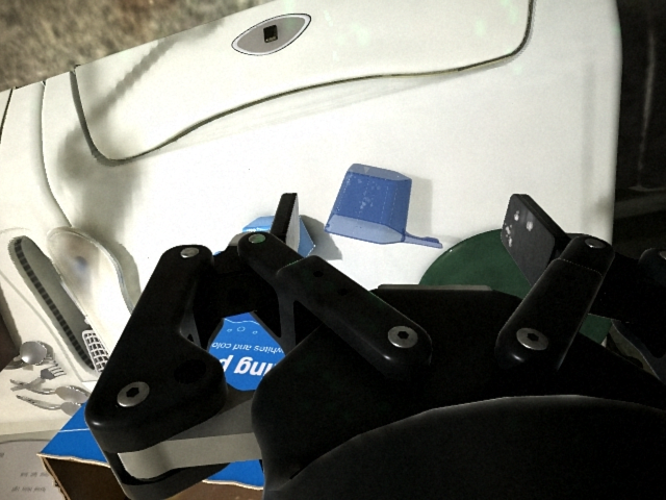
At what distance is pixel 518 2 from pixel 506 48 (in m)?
0.04

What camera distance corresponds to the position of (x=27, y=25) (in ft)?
4.68

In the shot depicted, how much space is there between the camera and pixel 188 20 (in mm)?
1325

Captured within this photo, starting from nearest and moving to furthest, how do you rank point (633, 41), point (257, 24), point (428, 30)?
point (428, 30) < point (257, 24) < point (633, 41)

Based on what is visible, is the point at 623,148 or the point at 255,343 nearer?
the point at 255,343

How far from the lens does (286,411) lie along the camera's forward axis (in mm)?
70

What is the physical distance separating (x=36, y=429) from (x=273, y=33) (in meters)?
0.85

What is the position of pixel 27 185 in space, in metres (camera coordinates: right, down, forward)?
(-0.414, -0.087, 0.537)

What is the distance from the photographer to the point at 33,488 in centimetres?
69.7

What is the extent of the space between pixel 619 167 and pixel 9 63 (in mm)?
2253

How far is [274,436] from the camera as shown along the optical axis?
67 mm

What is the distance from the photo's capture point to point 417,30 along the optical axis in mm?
395

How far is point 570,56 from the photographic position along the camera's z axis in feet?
1.18

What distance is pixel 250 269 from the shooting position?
0.11 metres

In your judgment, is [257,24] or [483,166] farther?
[257,24]

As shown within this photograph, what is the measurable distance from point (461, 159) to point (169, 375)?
399 mm

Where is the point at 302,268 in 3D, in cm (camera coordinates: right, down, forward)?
(-0.8, 0.5, 9.6)
